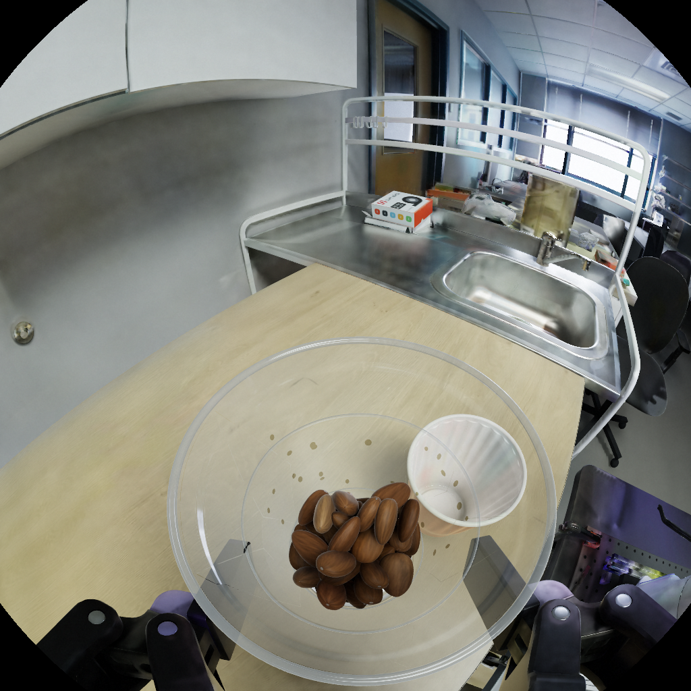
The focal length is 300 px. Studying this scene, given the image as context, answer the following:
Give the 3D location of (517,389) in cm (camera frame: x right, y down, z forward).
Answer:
(26.0, 6.7, 39.4)

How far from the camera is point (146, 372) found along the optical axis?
43.4cm

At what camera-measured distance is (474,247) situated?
2.752 ft

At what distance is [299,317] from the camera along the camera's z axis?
1.780 ft

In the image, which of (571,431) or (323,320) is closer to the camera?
(571,431)

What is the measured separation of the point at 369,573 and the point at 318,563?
23 mm

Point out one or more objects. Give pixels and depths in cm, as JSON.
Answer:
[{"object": "transparent cup", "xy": [411, 386], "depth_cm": 10.5}, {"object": "white flat box", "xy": [403, 228], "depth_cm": 91.5}, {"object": "almond", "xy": [338, 594], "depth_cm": 9.3}]

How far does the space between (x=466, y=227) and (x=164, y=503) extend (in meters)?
1.101

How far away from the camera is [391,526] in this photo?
10.7cm

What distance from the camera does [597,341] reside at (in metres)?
0.482

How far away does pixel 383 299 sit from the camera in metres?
0.585

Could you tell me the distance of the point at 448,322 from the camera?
52.4 centimetres

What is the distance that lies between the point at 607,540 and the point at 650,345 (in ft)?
4.564

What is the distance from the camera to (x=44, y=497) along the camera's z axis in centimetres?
23.1

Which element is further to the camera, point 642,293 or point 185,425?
point 642,293

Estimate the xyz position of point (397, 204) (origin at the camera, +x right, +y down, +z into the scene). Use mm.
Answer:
(176, -476, 914)

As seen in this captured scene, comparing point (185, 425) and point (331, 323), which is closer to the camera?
point (185, 425)

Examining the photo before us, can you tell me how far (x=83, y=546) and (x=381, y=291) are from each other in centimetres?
67.2
